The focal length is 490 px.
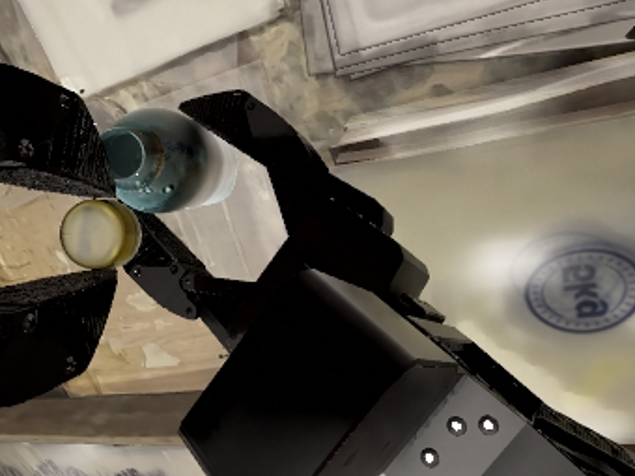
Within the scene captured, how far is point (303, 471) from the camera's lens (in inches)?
3.25

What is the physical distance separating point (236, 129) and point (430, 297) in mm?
230

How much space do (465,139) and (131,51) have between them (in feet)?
1.065

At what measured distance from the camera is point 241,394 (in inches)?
3.60

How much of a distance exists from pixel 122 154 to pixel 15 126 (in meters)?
0.182

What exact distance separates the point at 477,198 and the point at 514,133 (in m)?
0.048

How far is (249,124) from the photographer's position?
247mm

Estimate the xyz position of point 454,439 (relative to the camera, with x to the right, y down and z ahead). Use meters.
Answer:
(0.038, 0.056, 0.140)

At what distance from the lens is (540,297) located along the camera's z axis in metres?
0.380

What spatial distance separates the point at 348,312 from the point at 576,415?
397 millimetres

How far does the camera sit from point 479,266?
377 mm

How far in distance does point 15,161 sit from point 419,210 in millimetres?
287

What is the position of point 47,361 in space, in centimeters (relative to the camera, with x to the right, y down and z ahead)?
(-7.3, 3.3, 12.7)

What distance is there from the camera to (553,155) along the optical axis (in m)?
0.319

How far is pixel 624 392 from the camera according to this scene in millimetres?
387

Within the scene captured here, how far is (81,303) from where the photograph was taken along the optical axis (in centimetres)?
14.6

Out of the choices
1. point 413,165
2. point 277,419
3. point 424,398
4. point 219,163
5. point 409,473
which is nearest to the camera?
point 277,419

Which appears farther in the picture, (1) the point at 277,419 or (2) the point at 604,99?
(2) the point at 604,99

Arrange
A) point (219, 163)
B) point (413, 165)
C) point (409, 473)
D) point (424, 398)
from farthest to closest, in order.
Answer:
point (413, 165) → point (219, 163) → point (409, 473) → point (424, 398)

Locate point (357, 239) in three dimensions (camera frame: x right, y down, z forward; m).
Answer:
(0.015, 0.001, 0.197)

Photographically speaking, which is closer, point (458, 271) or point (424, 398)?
point (424, 398)

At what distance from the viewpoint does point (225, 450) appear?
0.090m

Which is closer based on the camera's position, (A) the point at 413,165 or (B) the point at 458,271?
(A) the point at 413,165
